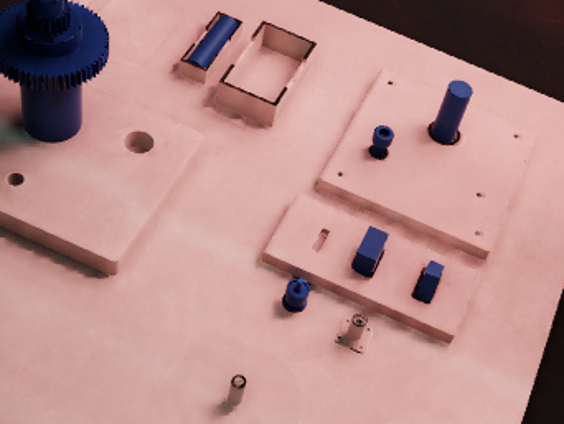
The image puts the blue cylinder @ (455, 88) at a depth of 638 millimetres.
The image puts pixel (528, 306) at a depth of 608 millimetres.
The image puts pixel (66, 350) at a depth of 551 millimetres.
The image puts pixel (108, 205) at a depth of 593 millimetres.
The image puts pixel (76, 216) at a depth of 586 millimetres.
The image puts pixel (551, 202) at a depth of 660 millimetres.
